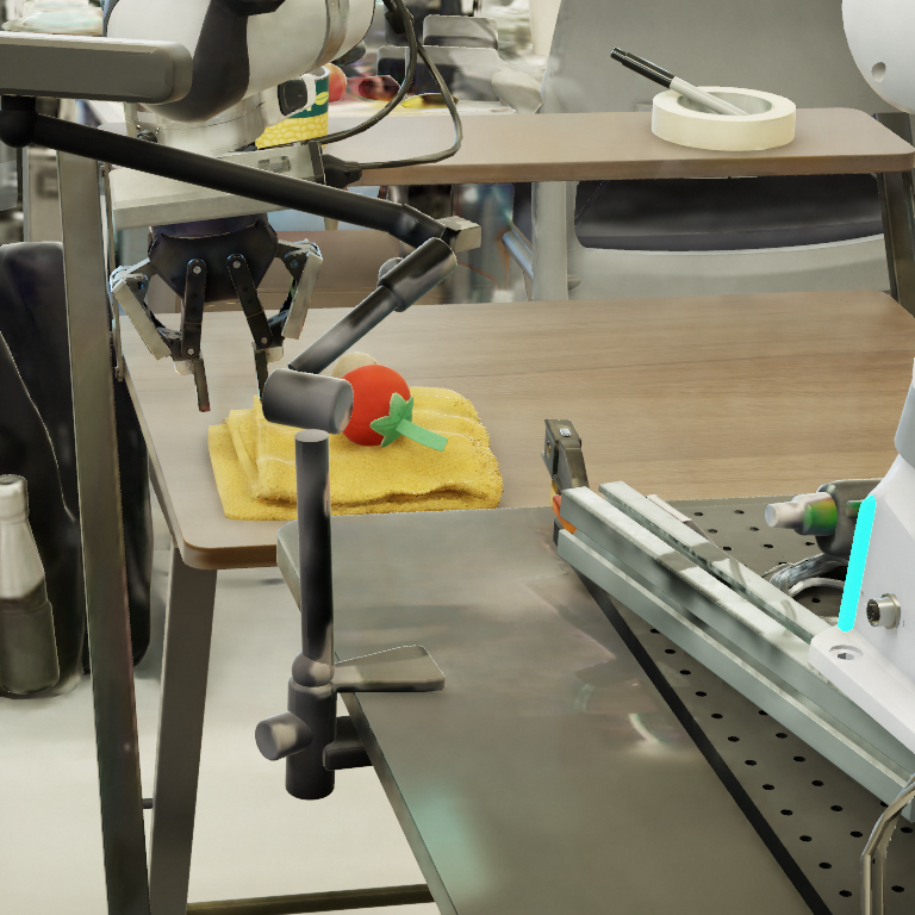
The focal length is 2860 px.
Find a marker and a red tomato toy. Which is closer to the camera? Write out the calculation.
Marker: at (673, 86), depth ≈ 227.7 cm
Red tomato toy: at (387, 409), depth ≈ 187.4 cm
Compare the depths: 187.4 < 227.7
Closer to the camera: red tomato toy
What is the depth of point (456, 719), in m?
1.44
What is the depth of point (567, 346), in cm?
217.2
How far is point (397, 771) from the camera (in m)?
1.38
